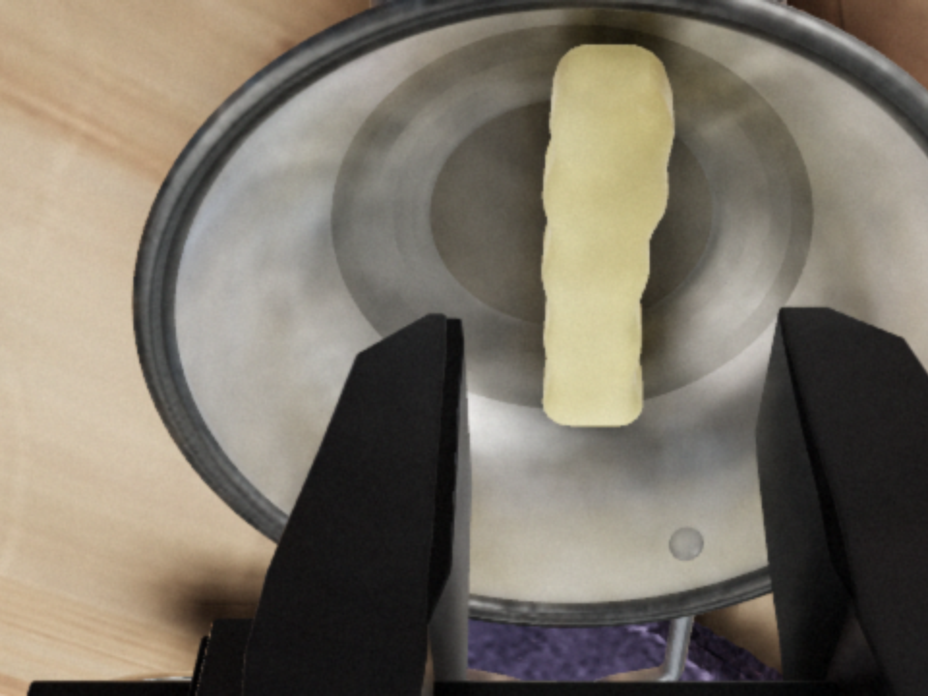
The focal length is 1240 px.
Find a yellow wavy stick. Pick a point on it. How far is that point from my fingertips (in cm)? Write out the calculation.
Where the fingertips would meet: pixel (614, 391), depth ≈ 13.0 cm
Yellow wavy stick: pixel (598, 261), depth ≈ 14.7 cm
Forward = object depth - fingertip depth = 14.7 - 13.0 = 1.7 cm
Right of the fingertips ≈ -0.1 cm
Down from the fingertips ≈ -1.5 cm
Straight-line distance = √(forward² + right² + down²) = √(1.7² + (-0.1)² + (-1.5)²) = 2.3 cm
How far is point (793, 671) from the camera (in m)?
0.110
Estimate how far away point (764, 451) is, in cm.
12.7
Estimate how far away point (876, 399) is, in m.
0.111
